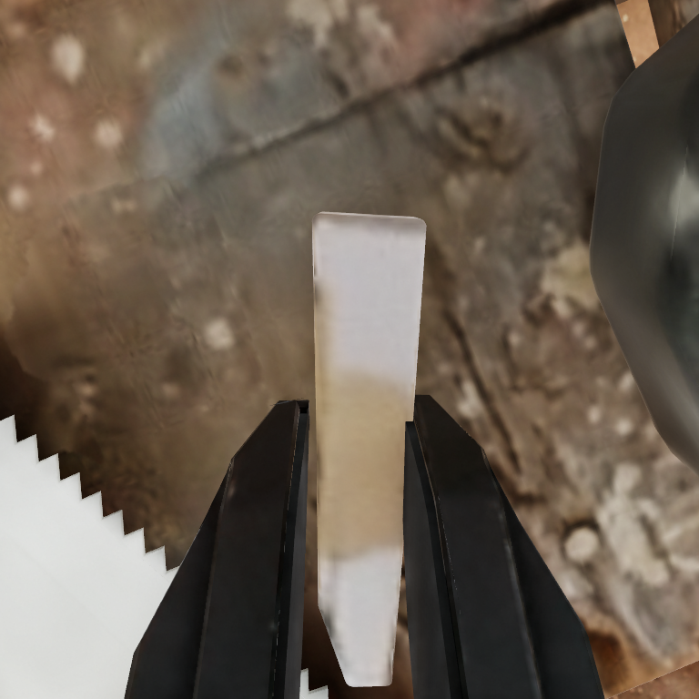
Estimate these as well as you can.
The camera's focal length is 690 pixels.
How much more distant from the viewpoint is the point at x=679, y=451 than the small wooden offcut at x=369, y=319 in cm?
about 2.8 centimeters
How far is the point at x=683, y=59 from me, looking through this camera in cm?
about 10.2 centimeters
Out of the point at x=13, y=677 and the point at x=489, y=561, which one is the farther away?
the point at x=13, y=677
